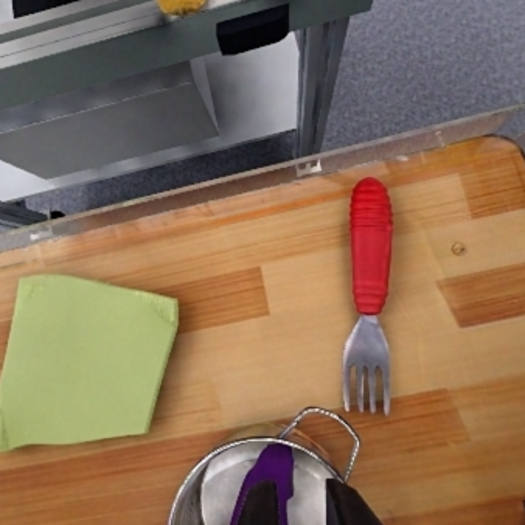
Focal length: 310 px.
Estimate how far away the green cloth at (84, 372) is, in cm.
17.5
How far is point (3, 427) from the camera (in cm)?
17.9
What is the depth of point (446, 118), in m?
0.703
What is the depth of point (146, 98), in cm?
41.4
